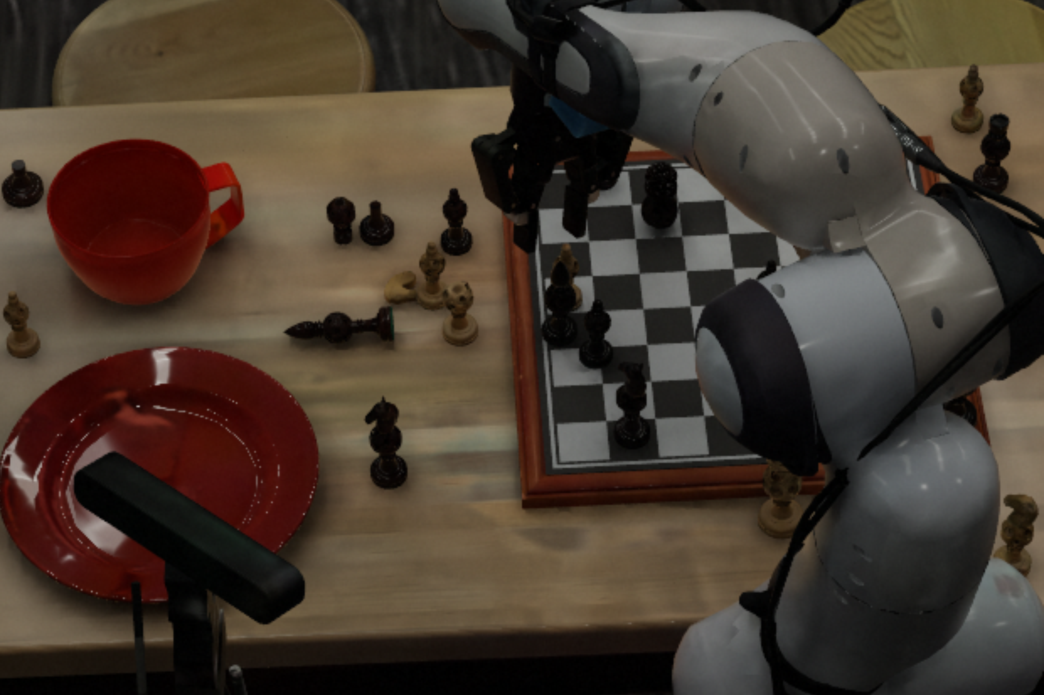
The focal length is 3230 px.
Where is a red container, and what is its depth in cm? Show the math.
Pixel: (113, 199)
Edges: (79, 275), (187, 154)
Size in the image = sqrt((187 - 79)^2 + (275 - 154)^2) = 162 px
Real size ≈ 14.2 cm
Depth = focal length * real size / size in the image = 3230 * 14.2 / 162 = 283.1 cm
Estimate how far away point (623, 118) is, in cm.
201.7
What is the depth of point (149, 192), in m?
2.783
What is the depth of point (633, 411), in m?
2.554
